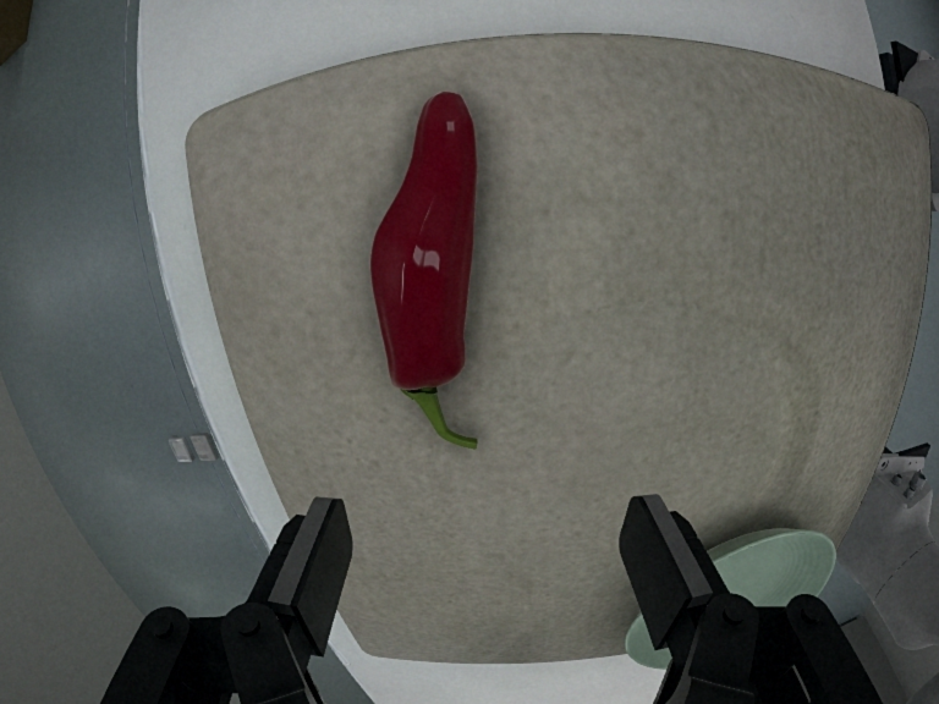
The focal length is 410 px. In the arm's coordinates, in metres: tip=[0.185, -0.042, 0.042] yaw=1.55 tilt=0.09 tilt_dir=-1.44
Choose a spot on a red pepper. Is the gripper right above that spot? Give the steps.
Red pepper: pixel (419, 227)
Going straight down, the gripper lands at: (498, 359)
Gap right in the picture: about -0.031 m
Gap up in the picture: about 0.069 m
Picture right, in the arm's axes = (cos(yaw), sin(yaw)) = (cos(1.55), sin(1.55)) = (0.021, 1.000)
Picture up, in the arm's axes = (-sin(yaw), cos(yaw)) = (-1.000, 0.021)
Move = gap right * picture right + gap up * picture up = -0.031 * (0.021, 1.000) + 0.069 * (-1.000, 0.021) = (-0.070, -0.030) m
Goal = tip + move = (0.185, -0.042) + (-0.070, -0.030) = (0.115, -0.072) m
Distance to move = sqrt((-0.070)^2 + (-0.030)^2) = 0.076 m
Lined up (within 0.02 m)? 0.076 >= 0.02, so no
